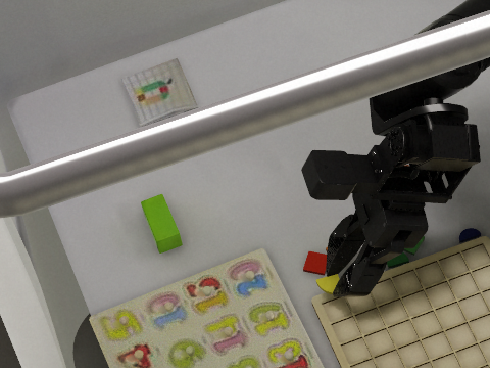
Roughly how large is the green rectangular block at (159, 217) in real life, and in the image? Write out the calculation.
True size: about 6.9 cm
Endpoints: (151, 197), (172, 249)
Apparent size = sqrt((172 - 151)^2 + (249 - 197)^2) = 56 px
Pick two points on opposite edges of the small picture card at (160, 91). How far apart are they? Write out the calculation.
True size: about 7.7 cm
Endpoints: (130, 102), (187, 82)
Apparent size = sqrt((187 - 130)^2 + (102 - 82)^2) = 60 px
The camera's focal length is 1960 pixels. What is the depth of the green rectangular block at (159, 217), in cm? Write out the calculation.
Depth = focal length * true size / apparent size = 1960 * 6.9 / 56 = 241.5 cm
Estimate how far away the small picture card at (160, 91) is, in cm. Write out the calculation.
Depth = focal length * true size / apparent size = 1960 * 7.7 / 60 = 251.5 cm
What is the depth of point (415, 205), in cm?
213.4
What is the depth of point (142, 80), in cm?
251.9
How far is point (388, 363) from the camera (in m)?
2.268
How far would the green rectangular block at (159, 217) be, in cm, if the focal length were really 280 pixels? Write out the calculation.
Depth = focal length * true size / apparent size = 280 * 6.9 / 56 = 34.5 cm
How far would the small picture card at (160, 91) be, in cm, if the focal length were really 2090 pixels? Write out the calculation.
Depth = focal length * true size / apparent size = 2090 * 7.7 / 60 = 268.2 cm
